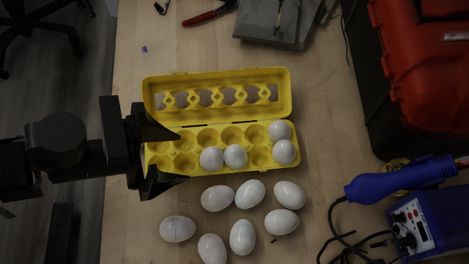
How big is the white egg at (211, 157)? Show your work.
Actual size ≈ 5.0 cm
Opposite edges: (211, 146), (211, 172)
Size in the image = 172 − 146 = 26 px
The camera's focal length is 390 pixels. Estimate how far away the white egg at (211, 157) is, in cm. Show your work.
Depth = focal length × actual size / size in the image = 390 × 5.0 / 26 = 75.0 cm
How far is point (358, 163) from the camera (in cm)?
78.3
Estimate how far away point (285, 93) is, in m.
0.799
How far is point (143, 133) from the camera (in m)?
0.631
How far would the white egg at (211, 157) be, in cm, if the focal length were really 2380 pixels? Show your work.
Depth = focal length × actual size / size in the image = 2380 × 5.0 / 26 = 457.7 cm
